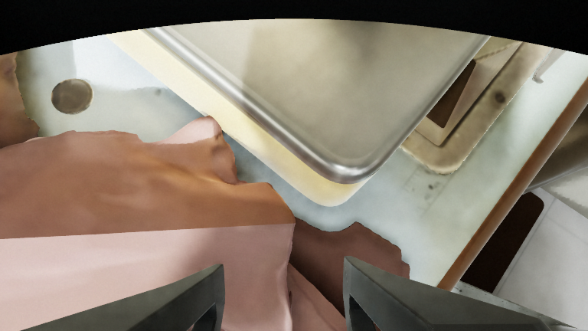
**Question:** As viewed from the wrist camera, by how much is the small round disc at (76, 103) above or below the gripper's line, in centimetres? A rough figure will do.
**Answer:** Up: 4 centimetres.

**Question:** Along the tool's pointing axis, how far past the tip is the small round disc at (76, 103), in centimetres? A rough figure will do.
**Answer:** 13 centimetres.

**Question:** How far from the tips of my gripper is the spot at pixel (312, 107), in centimetres? A rough figure will do.
**Answer:** 6 centimetres.

